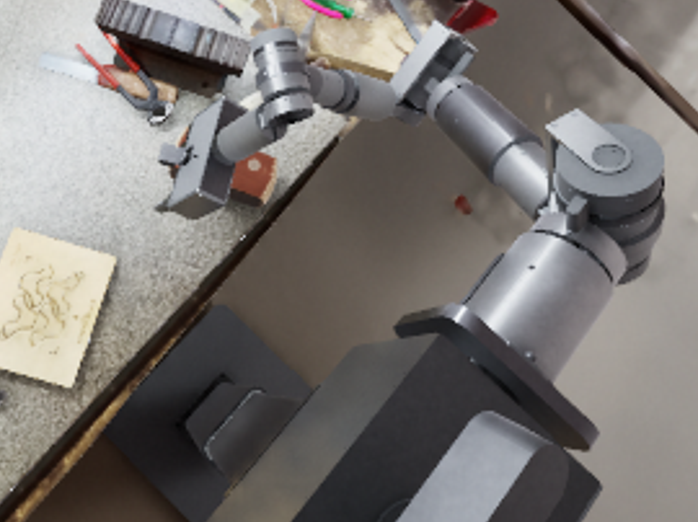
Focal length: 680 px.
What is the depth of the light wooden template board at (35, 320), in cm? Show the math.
Real span ≈ 20.5 cm
Opposite edges: (18, 371), (62, 240)
Span in the image = √((62 − 18)² + (371 − 240)²) = 138 px
Depth = focal length × real span / span in the image = 680 × 20.5 / 138 = 101.0 cm
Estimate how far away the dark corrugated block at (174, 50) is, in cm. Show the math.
Real span ≈ 25.3 cm
Opposite edges: (95, 25), (242, 73)
Span in the image = √((242 − 95)² + (73 − 25)²) = 155 px
Depth = focal length × real span / span in the image = 680 × 25.3 / 155 = 111.0 cm
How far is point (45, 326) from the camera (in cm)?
103.3
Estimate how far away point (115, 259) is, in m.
1.083
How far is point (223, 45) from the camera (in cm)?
111.8
